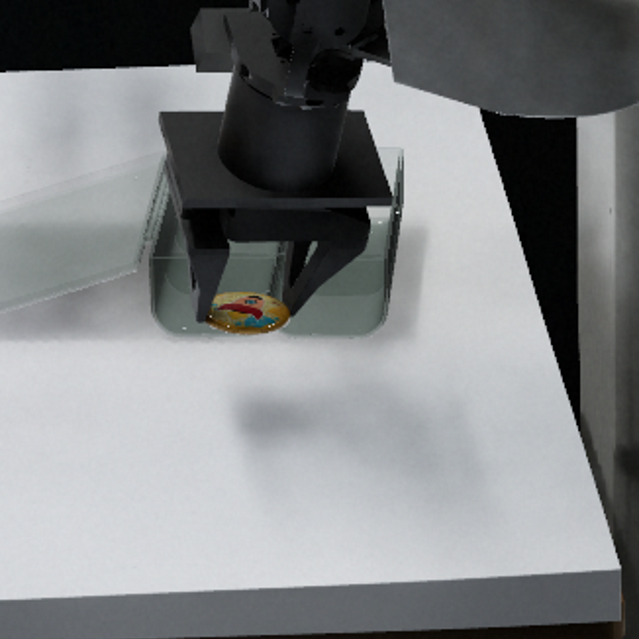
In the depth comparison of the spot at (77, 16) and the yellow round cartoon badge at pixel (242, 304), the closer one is the yellow round cartoon badge at pixel (242, 304).
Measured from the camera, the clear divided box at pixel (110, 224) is 2.86 metres away.
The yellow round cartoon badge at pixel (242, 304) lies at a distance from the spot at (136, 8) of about 1.45 metres.
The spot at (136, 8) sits 4.11 metres from the camera.
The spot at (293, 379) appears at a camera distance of 2.73 metres.
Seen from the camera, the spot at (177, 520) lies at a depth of 2.56 metres.
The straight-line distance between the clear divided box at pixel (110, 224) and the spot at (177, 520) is 0.34 metres.
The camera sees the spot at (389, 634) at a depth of 2.49 metres.
